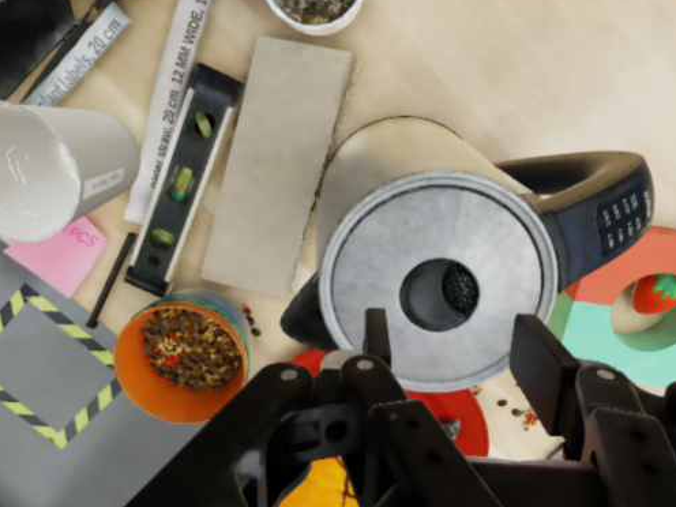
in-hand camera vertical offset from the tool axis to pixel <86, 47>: Up 127 mm.
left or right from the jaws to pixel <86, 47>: Left.
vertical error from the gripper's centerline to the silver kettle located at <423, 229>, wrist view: Up 22 mm.
